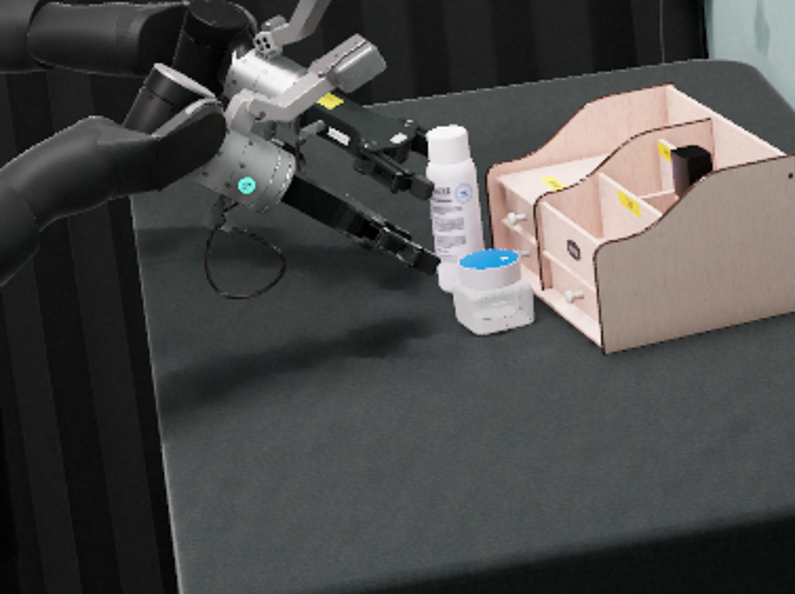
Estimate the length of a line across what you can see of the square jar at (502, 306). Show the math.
Actual span: about 6.9 cm
Endpoints: (455, 308), (533, 305)
Span in the image = sqrt((533 - 455)^2 + (308 - 305)^2) = 78 px
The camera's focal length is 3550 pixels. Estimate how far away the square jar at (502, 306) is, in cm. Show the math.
Depth = focal length * actual span / span in the image = 3550 * 6.9 / 78 = 314.0 cm
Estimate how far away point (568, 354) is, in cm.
301.9
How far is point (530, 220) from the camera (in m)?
3.180
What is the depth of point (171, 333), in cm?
316.0
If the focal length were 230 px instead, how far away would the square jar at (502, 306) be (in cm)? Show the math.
Depth = focal length * actual span / span in the image = 230 * 6.9 / 78 = 20.3 cm
